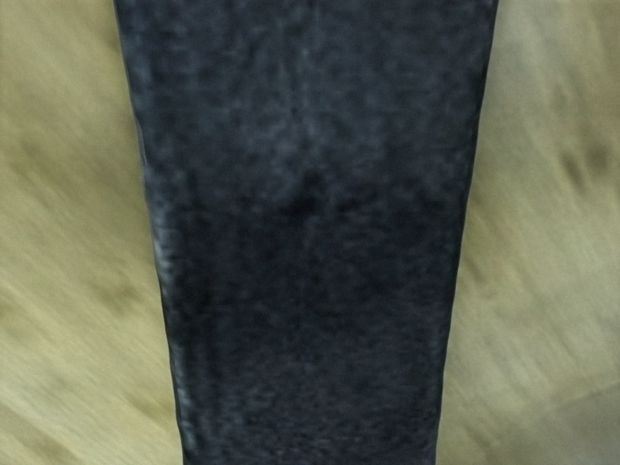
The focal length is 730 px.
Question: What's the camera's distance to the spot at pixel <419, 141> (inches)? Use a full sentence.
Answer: The distance from the camera to the spot at pixel <419, 141> is 3.8in.

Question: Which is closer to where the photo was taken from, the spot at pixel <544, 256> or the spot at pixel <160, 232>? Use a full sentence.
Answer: Of the spot at pixel <544, 256> and the spot at pixel <160, 232>, the shallower in depth is the spot at pixel <160, 232>.

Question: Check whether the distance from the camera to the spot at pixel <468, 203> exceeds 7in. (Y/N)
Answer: N

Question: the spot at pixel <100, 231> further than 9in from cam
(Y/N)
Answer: N

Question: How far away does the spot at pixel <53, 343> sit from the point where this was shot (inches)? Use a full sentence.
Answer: The spot at pixel <53, 343> has a depth from the camera of 6.3in.

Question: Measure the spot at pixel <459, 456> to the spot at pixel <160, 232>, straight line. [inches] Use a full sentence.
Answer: In the real scene, the spot at pixel <459, 456> and the spot at pixel <160, 232> are separated by 4.3in, point to point.

